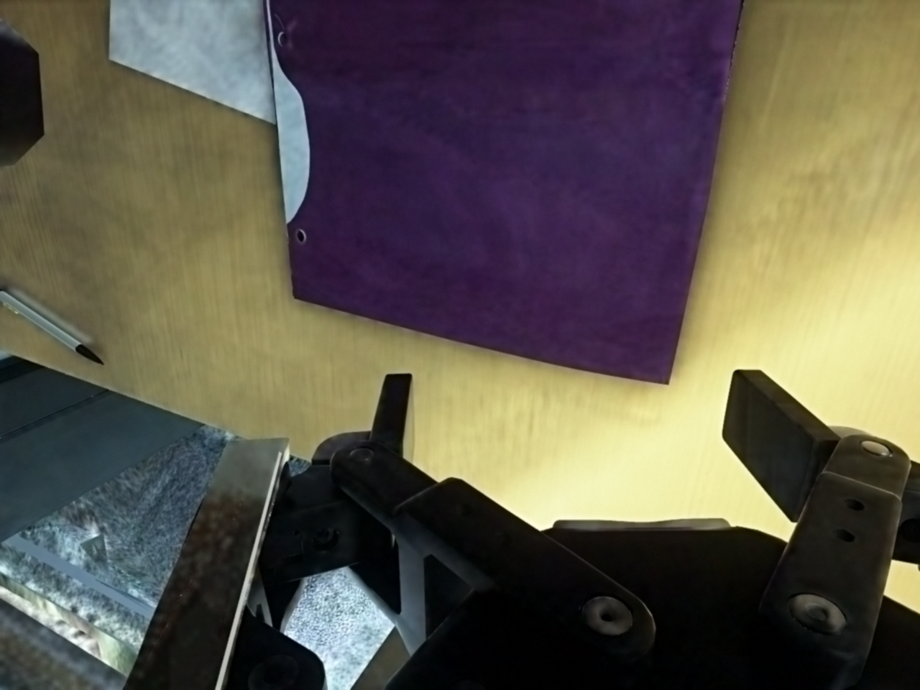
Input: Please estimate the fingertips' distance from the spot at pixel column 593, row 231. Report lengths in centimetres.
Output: 12.0 cm
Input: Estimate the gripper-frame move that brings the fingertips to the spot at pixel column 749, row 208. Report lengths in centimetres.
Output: right 9.5 cm / up 3.5 cm / forward 9.9 cm
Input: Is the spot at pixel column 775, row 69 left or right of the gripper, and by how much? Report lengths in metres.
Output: right 0.095 m
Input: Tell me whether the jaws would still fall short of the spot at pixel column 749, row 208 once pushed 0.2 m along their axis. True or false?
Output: false
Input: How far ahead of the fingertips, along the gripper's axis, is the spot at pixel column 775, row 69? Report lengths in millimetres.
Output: 98 mm
